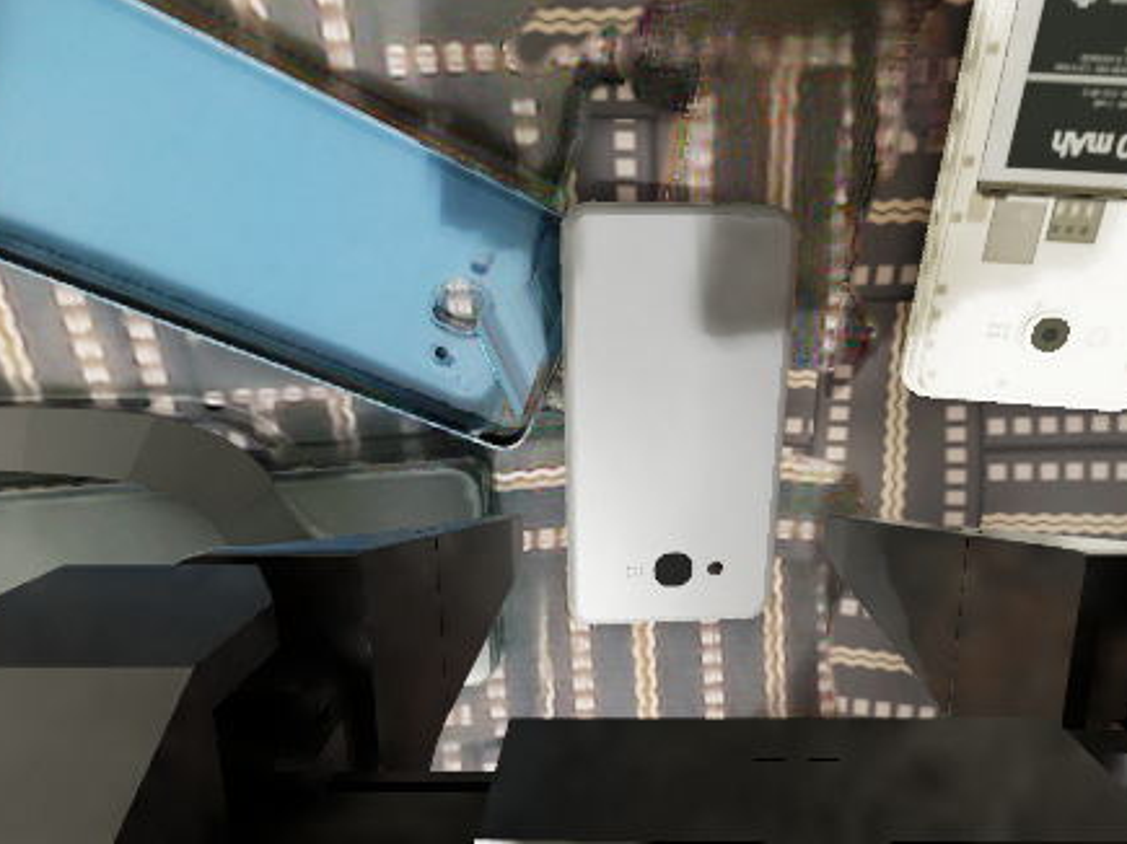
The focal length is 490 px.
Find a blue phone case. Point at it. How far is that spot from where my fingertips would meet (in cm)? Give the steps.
Where the fingertips would meet: pixel (674, 528), depth ≈ 14.1 cm
Blue phone case: pixel (187, 166), depth ≈ 13.7 cm
Ahead = object depth - fingertip depth = 13.7 - 14.1 = -0.4 cm
Right of the fingertips ≈ -13.7 cm
Down from the fingertips ≈ -10.3 cm
Total distance = √(ahead² + right² + down²) = √((-0.4)² + (-13.7)² + (-10.3)²) = 17.1 cm
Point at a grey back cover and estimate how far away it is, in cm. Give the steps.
Pixel: (664, 402)
Edges: (680, 201), (680, 620)
Apparent size = 620 - 201 = 419 px
Physical size ≈ 14.4 cm
Distance from the camera = focal length × physical size / apparent size = 490 × 14.4 / 419 = 16.8 cm
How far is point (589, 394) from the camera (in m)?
0.16
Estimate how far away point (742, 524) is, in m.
0.17
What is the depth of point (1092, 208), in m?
0.14
